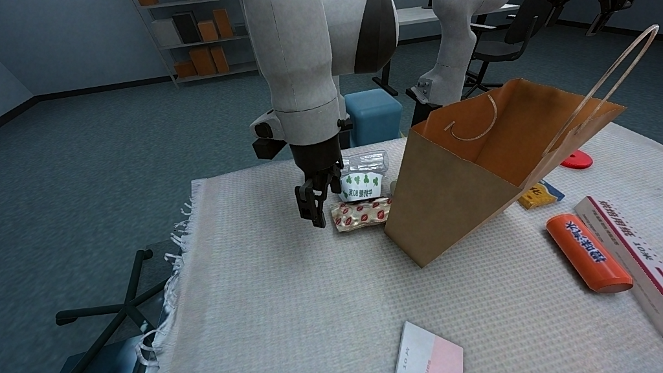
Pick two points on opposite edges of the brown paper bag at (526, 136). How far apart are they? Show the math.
Real span ≈ 15.6 cm
Edges: (490, 90), (552, 169)
Span in the image = √((552 − 490)² + (169 − 90)²) = 100 px
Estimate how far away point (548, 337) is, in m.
0.352
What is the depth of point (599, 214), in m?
0.460
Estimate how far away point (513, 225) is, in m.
0.500
